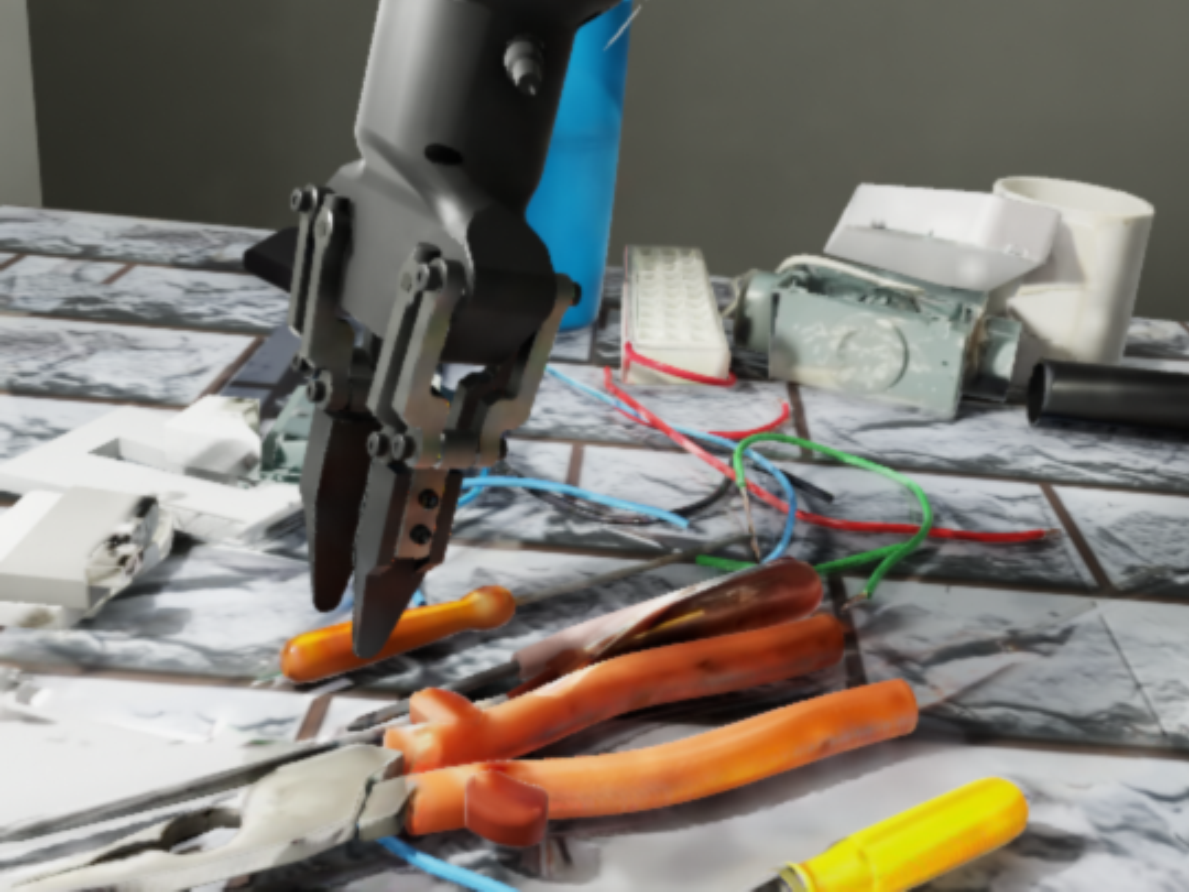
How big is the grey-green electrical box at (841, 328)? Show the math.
Physical span ≈ 13.4 cm
Edges: (736, 306), (1012, 365)
Span in the image = √((1012 − 736)² + (365 − 306)²) = 282 px
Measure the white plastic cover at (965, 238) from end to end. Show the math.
Physical span ≈ 10.2 cm
Edges: (845, 207), (1045, 259)
Span in the image = √((1045 − 845)² + (259 − 207)²) = 207 px
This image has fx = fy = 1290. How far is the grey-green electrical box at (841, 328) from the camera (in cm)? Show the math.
Depth = focal length × physical span / span in the image = 1290 × 13.4 / 282 = 61.3 cm
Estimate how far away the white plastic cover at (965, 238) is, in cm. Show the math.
Depth = focal length × physical span / span in the image = 1290 × 10.2 / 207 = 63.6 cm
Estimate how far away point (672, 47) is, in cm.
211.7
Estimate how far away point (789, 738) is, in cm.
34.1
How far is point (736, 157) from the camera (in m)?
2.18
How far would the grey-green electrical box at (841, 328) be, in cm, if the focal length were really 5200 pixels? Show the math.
Depth = focal length × physical span / span in the image = 5200 × 13.4 / 282 = 247.1 cm
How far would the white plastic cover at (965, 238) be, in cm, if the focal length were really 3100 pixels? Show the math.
Depth = focal length × physical span / span in the image = 3100 × 10.2 / 207 = 152.8 cm
